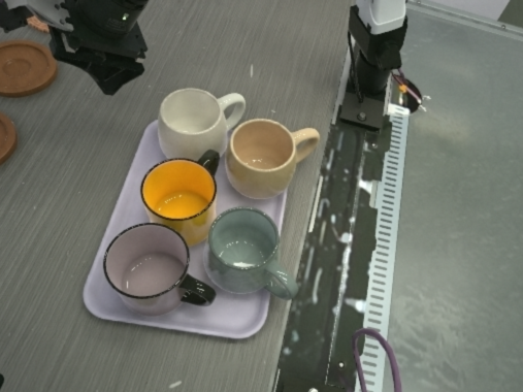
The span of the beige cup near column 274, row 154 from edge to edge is 0.092 m.
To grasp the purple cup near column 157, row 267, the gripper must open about 0.080 m.
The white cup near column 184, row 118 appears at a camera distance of 0.653 m.
